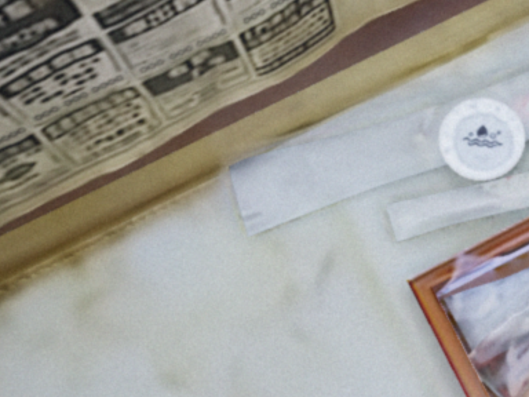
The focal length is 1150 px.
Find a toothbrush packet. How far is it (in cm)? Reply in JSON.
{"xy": [382, 160], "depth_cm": 56.8}
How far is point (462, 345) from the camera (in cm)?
52.2
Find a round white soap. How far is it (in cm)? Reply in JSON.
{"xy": [464, 137], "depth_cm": 56.6}
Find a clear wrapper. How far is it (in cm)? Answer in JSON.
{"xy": [525, 337], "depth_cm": 53.0}
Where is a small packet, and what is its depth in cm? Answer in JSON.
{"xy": [463, 201], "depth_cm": 55.9}
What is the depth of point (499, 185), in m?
0.560
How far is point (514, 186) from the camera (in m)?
0.560
